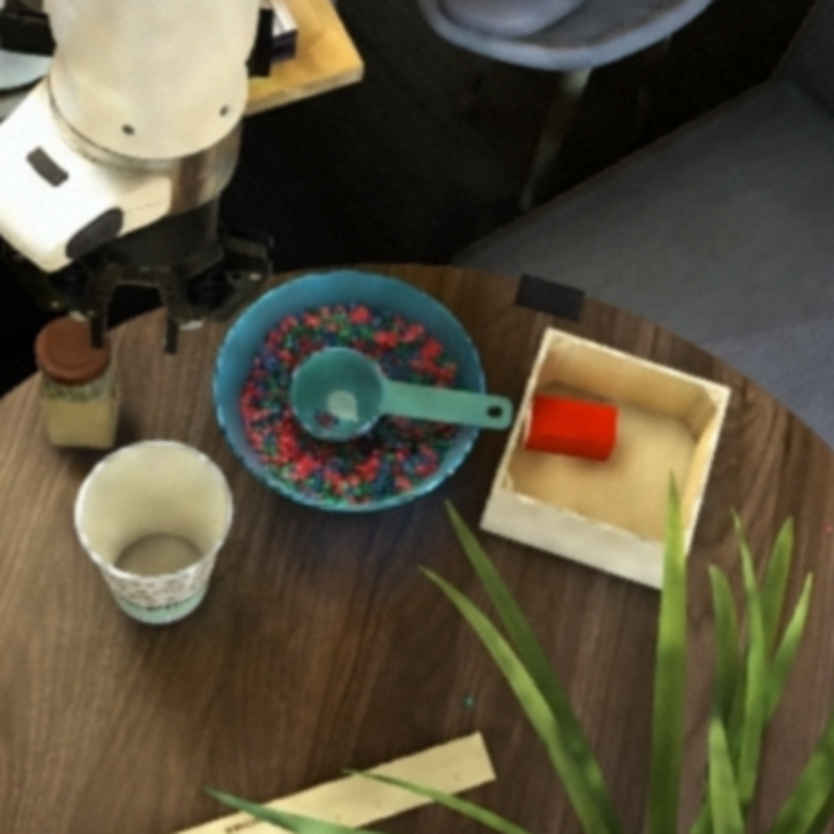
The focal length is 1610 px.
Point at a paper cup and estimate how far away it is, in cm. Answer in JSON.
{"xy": [135, 494], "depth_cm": 98.9}
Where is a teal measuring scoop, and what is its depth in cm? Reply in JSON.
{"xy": [337, 394], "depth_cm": 106.8}
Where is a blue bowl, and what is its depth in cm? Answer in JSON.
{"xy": [380, 289], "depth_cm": 109.2}
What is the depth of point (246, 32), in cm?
67.8
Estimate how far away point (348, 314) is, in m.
1.094
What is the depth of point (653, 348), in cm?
117.2
